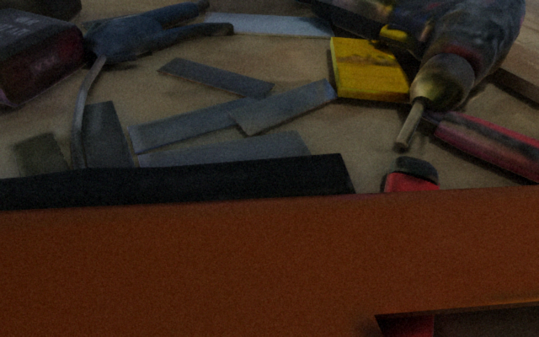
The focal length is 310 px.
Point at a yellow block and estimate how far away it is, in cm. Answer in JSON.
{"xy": [365, 66], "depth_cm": 27.8}
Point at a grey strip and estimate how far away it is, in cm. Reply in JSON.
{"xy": [178, 123], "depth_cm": 22.4}
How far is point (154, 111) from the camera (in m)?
0.236
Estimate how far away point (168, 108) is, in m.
0.240
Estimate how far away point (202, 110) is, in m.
0.236
